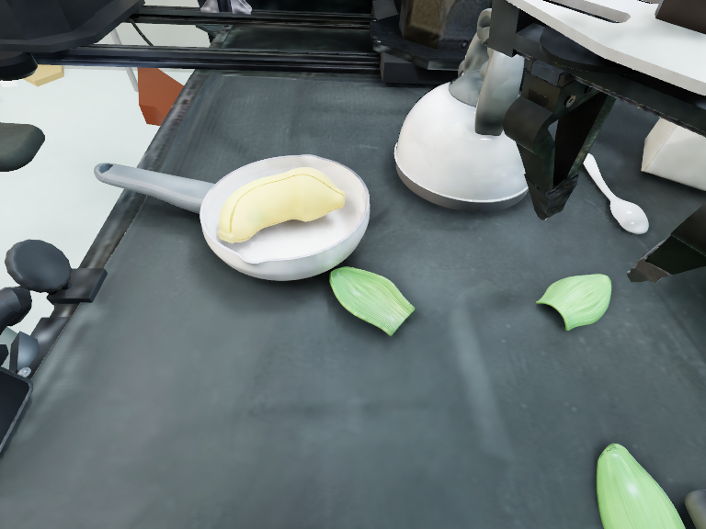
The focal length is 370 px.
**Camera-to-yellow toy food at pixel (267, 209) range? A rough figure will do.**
About 25 centimeters.

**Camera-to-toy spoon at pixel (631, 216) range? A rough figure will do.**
About 29 centimeters.

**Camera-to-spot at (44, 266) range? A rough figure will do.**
About 21 centimeters.

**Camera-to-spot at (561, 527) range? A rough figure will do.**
About 16 centimeters.

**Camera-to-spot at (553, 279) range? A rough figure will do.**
About 26 centimeters.

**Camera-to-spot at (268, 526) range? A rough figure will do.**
About 16 centimeters.

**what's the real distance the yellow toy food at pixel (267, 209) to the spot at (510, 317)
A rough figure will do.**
About 18 centimeters.

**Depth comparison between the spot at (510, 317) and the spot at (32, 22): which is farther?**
The spot at (32, 22).

